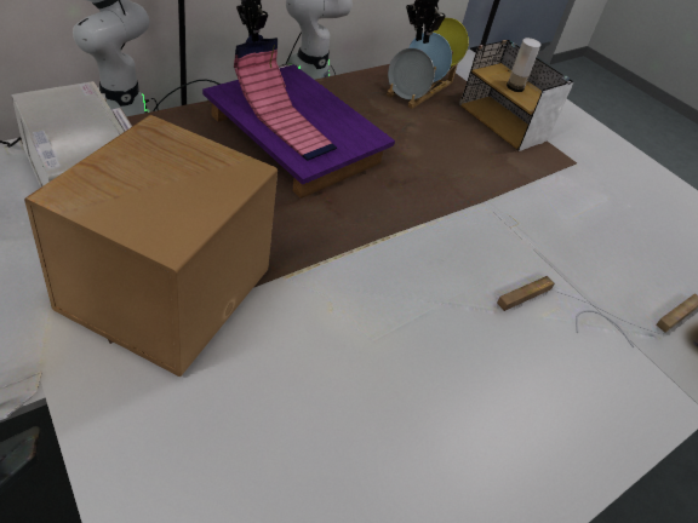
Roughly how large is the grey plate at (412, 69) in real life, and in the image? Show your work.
Physical span ≈ 18.2 cm
Edge pixels: (411, 48), (411, 99)
Span in pixels = 99 − 48 = 51 px
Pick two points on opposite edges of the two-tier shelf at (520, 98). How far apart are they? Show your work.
Physical span ≈ 35.7 cm
Edge pixels: (471, 67), (556, 122)
Span in pixels = √((556 − 471)² + (122 − 67)²) = 101 px
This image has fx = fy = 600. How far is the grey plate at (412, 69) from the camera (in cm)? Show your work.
Distance from the camera = focal length × physical span / span in pixels = 600 × 18.2 / 51 = 214.1 cm
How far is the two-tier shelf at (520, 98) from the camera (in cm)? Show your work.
Distance from the camera = focal length × physical span / span in pixels = 600 × 35.7 / 101 = 212.1 cm
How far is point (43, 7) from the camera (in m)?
2.13
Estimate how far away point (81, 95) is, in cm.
160.6
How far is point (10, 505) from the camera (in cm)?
166.9
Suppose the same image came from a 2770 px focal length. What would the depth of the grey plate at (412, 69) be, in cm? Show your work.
Distance from the camera = focal length × physical span / span in pixels = 2770 × 18.2 / 51 = 988.5 cm
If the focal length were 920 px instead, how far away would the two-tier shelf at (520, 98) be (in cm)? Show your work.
Distance from the camera = focal length × physical span / span in pixels = 920 × 35.7 / 101 = 325.2 cm
